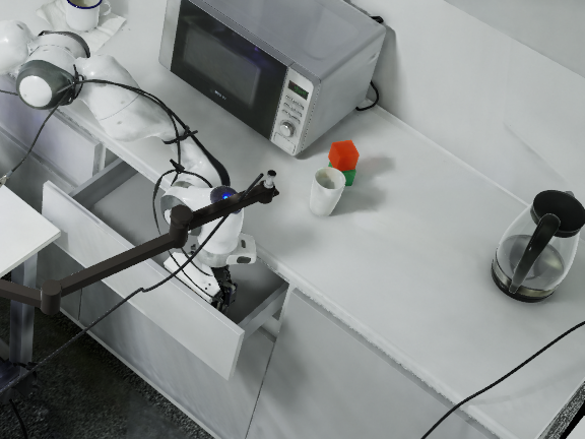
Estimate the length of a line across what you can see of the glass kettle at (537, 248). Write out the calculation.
Actual span ≈ 24.4 cm
Edge pixels: (516, 291), (566, 191)
Span in the image = √((566 - 516)² + (291 - 191)²) = 112 px
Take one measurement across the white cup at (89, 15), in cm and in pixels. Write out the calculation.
Actual span ≈ 9.5 cm
Edge pixels: (66, 15), (103, 15)
Span in the image = 103 - 66 = 37 px
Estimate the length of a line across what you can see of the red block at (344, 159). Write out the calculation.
Actual span ≈ 6.8 cm
Edge pixels: (341, 141), (346, 170)
Span in the image = √((346 - 341)² + (170 - 141)²) = 29 px
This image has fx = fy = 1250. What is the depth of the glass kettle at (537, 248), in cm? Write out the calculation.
Depth = focal length · actual span / span in the image = 1250 · 24.4 / 112 = 272.3 cm
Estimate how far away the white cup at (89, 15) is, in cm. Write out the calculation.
Depth = focal length · actual span / span in the image = 1250 · 9.5 / 37 = 320.9 cm
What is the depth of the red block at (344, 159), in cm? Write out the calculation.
Depth = focal length · actual span / span in the image = 1250 · 6.8 / 29 = 293.1 cm
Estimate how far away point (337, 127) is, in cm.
304.8
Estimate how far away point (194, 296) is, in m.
2.734
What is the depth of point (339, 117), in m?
3.020
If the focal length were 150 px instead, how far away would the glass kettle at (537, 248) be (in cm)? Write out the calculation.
Depth = focal length · actual span / span in the image = 150 · 24.4 / 112 = 32.7 cm
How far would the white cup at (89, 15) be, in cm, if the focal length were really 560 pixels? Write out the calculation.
Depth = focal length · actual span / span in the image = 560 · 9.5 / 37 = 143.8 cm
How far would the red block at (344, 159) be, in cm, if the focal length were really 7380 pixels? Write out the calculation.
Depth = focal length · actual span / span in the image = 7380 · 6.8 / 29 = 1730.5 cm
